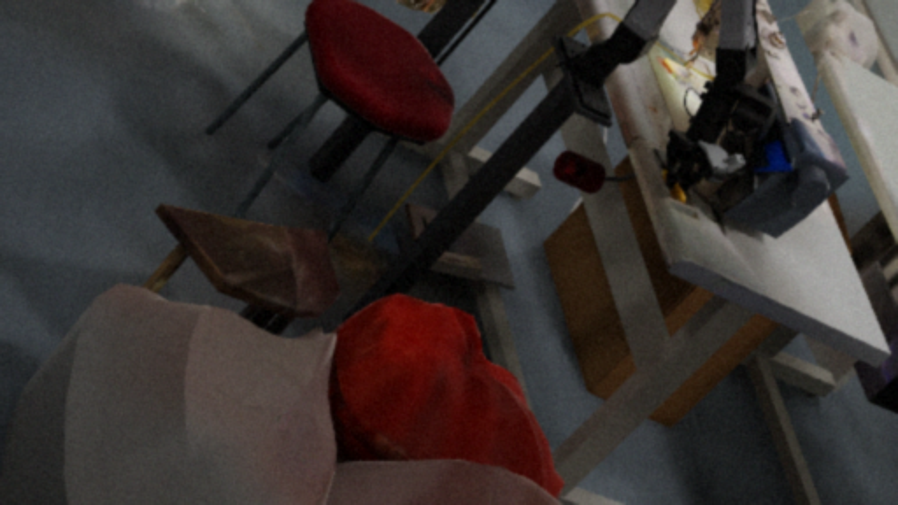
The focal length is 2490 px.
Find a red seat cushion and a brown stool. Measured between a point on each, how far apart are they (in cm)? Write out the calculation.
Red seat cushion: at (351, 65), depth ≈ 471.1 cm
Brown stool: at (302, 274), depth ≈ 434.9 cm
Offset across the image ≈ 39.8 cm
Depth offset = 471.1 - 434.9 = 36.2 cm
Total distance = √(offset across the image² + depth offset²) = √(39.8² + 36.2²) = 53.8 cm
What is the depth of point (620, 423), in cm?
477.7
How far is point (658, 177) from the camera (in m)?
4.498
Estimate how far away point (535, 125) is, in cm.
459.7
